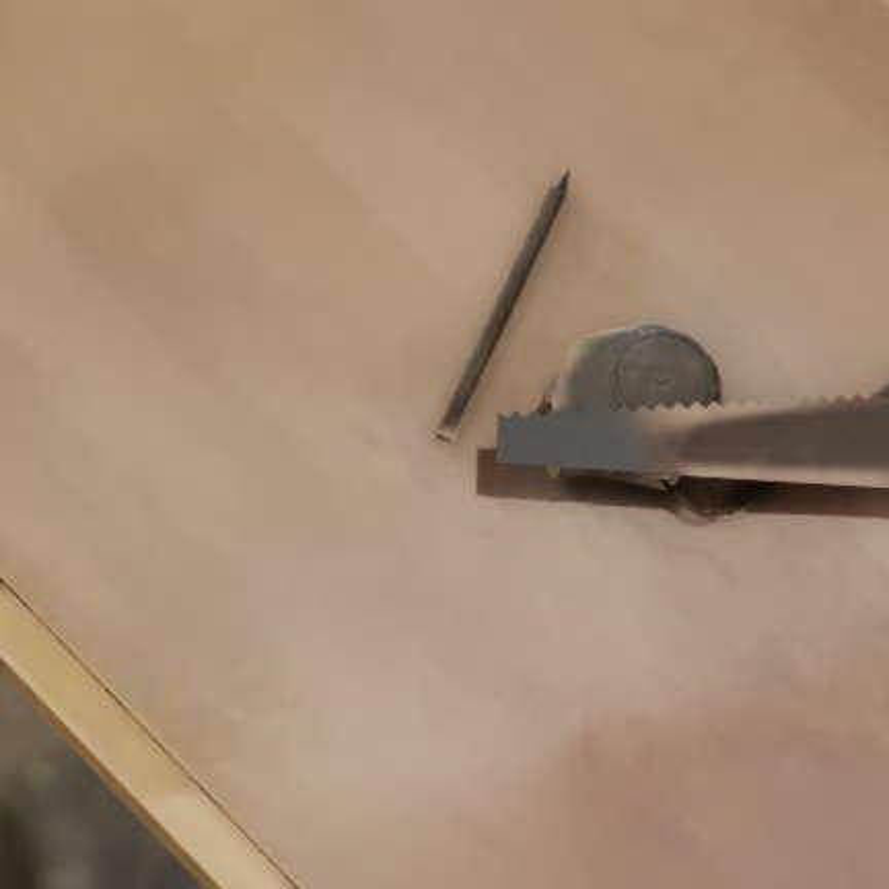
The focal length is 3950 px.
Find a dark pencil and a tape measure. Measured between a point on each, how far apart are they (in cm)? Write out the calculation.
Dark pencil: pixel (529, 252), depth ~ 170.7 cm
Tape measure: pixel (671, 354), depth ~ 166.3 cm
Difference across the image ~ 7.8 cm
Depth difference = 170.7 - 166.3 = 4.4 cm
Total distance = sqrt(difference across the image**2 + depth difference**2) = sqrt(7.8**2 + 4.4**2) = 9.0 cm
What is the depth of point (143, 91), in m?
1.744
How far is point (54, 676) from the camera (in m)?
1.645
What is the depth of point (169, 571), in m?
1.659
